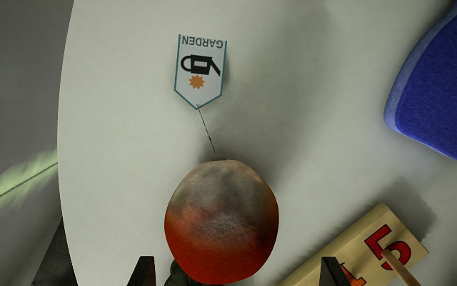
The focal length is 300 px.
Moving straight along its axis, the tool tip reaches the level of pixel (433,5) after 7.1 cm.
Measured against the claw, pixel (345,265) lies right.
To be level with pixel (126,273), the gripper must still advance 7.3 cm.
